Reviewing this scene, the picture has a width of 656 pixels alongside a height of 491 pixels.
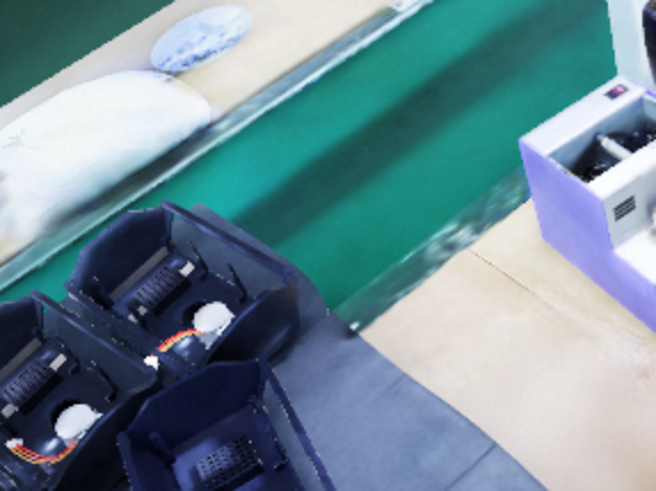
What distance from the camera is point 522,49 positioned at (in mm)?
1188

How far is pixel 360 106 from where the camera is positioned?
3.973ft

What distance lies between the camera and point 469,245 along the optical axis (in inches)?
38.32

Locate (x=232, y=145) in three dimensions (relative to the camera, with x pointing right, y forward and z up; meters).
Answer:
(-0.126, 1.239, 0.133)

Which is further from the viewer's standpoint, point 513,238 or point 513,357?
point 513,238

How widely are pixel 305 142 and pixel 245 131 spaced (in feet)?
0.335

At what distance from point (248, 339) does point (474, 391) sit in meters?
0.239

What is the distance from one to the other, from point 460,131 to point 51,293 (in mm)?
526

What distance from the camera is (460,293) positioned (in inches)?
36.64

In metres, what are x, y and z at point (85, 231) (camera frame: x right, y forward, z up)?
(-0.304, 1.194, 0.018)

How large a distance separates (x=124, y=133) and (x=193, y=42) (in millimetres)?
237

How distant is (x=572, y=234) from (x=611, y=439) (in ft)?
0.640

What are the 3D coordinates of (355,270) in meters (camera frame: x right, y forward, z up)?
(0.030, 1.004, -0.027)

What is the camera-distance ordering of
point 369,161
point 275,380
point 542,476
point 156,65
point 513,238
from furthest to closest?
point 156,65
point 369,161
point 513,238
point 542,476
point 275,380

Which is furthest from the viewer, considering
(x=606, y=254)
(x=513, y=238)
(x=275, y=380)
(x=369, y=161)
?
(x=369, y=161)

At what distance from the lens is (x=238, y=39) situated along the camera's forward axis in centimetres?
141.6

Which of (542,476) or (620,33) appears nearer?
(542,476)

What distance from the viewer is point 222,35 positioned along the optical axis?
141.5 cm

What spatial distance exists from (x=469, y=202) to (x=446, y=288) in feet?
0.419

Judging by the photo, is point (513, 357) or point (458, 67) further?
point (458, 67)

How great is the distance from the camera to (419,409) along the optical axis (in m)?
0.685

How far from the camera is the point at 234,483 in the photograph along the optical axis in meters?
0.669

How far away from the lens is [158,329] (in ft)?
2.643
